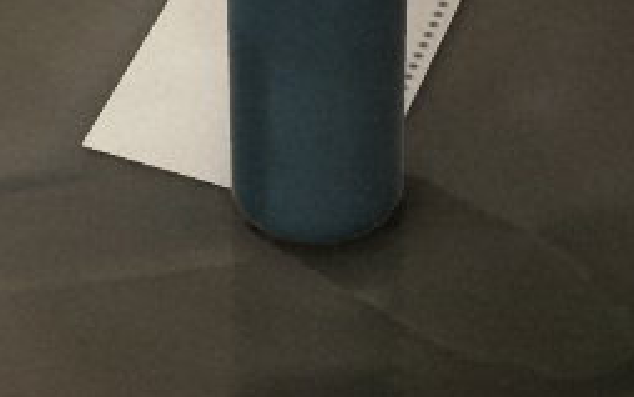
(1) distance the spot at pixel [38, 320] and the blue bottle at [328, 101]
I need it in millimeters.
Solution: around 140 millimeters
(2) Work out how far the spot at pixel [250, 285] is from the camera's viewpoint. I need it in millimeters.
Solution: around 1220 millimeters
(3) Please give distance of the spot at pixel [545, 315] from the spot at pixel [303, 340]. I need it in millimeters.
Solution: around 94 millimeters
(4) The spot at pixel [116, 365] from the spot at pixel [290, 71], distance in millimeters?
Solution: around 130 millimeters
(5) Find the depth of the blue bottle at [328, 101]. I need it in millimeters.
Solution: around 1188 millimeters
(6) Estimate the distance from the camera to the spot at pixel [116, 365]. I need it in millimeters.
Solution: around 1185 millimeters
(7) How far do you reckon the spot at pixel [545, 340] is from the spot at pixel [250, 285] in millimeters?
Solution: around 118 millimeters
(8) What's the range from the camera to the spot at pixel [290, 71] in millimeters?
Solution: around 1181 millimeters
